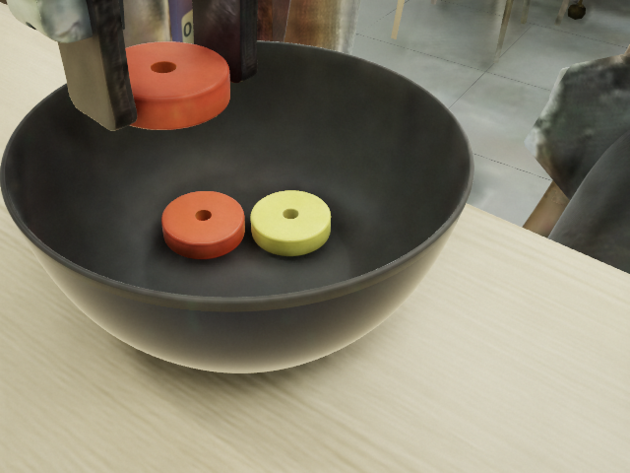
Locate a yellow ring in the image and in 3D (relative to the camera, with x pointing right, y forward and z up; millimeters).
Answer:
(295, 227), at (-8, 291, 4)

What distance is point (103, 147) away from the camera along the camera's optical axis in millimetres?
296

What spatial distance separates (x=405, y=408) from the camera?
0.239 metres

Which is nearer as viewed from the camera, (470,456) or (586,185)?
(470,456)

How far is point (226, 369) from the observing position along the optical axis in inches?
8.76

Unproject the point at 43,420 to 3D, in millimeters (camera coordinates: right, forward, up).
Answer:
(-94, 229, -63)

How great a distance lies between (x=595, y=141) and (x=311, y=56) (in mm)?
335

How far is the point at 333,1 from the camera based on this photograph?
90.5 centimetres

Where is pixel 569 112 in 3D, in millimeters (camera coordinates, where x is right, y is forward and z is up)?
(213, 555, 103)

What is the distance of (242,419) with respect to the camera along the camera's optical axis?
0.233 metres

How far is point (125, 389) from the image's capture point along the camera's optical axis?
240 mm

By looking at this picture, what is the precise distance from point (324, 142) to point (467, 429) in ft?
0.507

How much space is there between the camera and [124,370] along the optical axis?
247mm

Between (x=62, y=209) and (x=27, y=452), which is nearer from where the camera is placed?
(x=27, y=452)

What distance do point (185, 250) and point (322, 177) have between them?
0.261 ft

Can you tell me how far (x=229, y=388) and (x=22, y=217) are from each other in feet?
0.310

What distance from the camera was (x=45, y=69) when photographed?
0.423 m

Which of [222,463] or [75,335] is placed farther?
[75,335]
